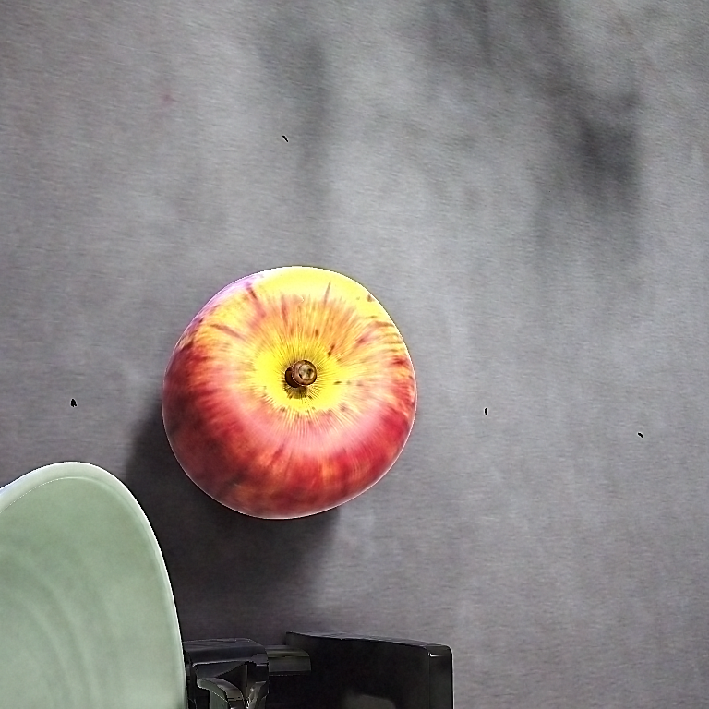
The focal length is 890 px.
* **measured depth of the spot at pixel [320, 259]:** 312 mm
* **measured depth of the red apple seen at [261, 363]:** 230 mm
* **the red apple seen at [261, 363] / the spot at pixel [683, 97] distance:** 275 mm
